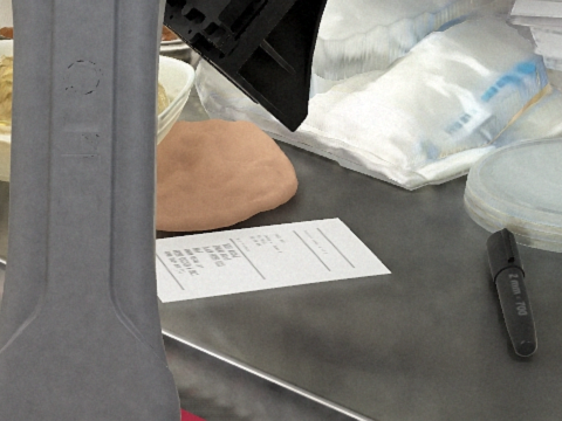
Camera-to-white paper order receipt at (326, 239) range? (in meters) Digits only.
1.22

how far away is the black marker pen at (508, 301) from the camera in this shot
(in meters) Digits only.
1.12

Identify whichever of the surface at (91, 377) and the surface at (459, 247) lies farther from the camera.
surface at (459, 247)

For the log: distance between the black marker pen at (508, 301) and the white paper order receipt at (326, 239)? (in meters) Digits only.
0.14

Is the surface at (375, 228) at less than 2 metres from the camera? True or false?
True.

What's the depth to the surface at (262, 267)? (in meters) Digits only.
1.18

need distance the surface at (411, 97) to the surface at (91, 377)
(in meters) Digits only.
0.69

